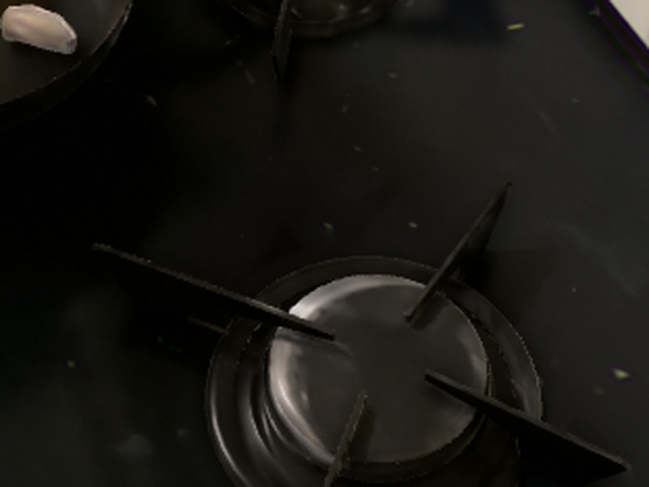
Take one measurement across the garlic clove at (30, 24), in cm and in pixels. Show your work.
Real span ~ 3.3 cm
Edges: (0, 18), (74, 34)
Apparent span = sqrt((74 - 0)**2 + (34 - 18)**2) = 76 px
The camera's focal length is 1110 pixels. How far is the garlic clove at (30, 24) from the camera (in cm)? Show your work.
Distance = focal length * real span / apparent span = 1110 * 3.3 / 76 = 48.2 cm
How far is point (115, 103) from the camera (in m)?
0.522
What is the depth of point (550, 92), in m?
0.582
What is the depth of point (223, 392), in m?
0.467
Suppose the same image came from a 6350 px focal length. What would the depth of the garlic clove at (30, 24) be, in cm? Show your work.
Distance = focal length * real span / apparent span = 6350 * 3.3 / 76 = 275.7 cm
